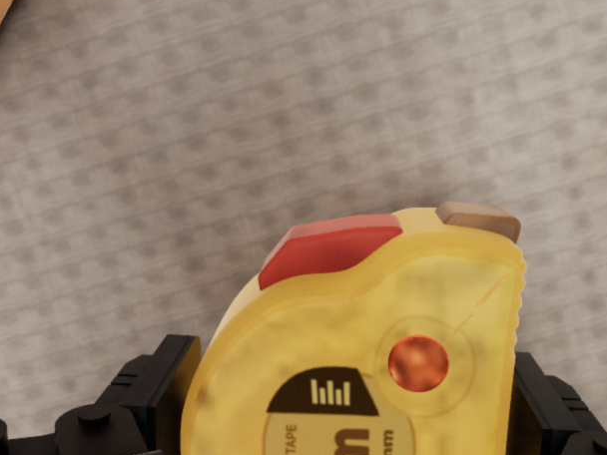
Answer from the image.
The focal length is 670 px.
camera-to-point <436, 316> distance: 4.9 inches
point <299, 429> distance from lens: 5.1 inches
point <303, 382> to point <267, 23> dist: 3.7 inches
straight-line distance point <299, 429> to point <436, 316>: 1.4 inches
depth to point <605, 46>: 6.6 inches
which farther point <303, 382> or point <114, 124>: point <114, 124>
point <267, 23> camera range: 6.8 inches
